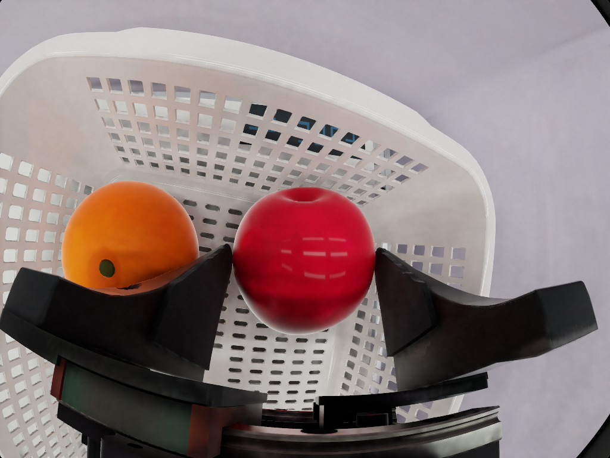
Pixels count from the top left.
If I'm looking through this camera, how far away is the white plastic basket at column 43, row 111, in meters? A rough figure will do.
roughly 0.07 m
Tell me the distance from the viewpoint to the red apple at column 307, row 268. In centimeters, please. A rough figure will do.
roughly 10 cm
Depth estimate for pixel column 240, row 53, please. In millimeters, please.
roughly 76 mm
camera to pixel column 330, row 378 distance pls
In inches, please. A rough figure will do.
roughly 8 in
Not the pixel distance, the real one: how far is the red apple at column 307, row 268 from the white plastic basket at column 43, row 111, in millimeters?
roughly 145 mm
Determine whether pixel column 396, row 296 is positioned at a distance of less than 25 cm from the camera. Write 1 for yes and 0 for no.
1
